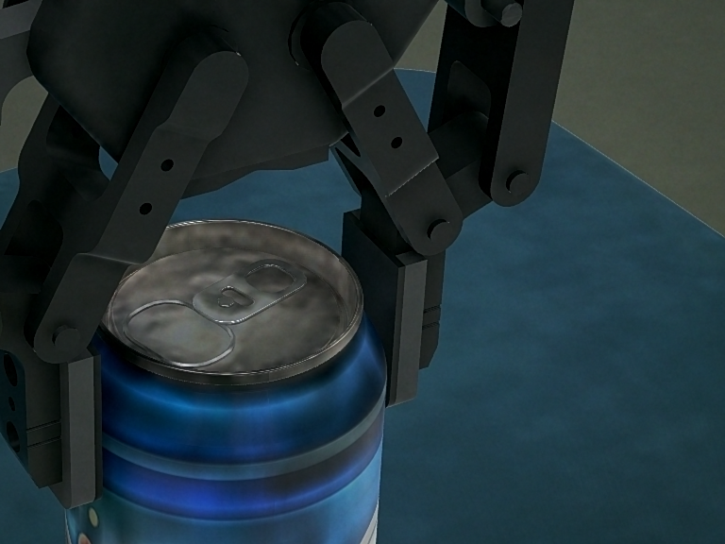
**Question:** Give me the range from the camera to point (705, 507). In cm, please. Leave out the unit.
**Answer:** 73.0

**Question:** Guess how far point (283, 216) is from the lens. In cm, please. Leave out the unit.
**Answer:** 85.1

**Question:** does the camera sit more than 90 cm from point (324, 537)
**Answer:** no

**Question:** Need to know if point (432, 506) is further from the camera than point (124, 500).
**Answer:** yes

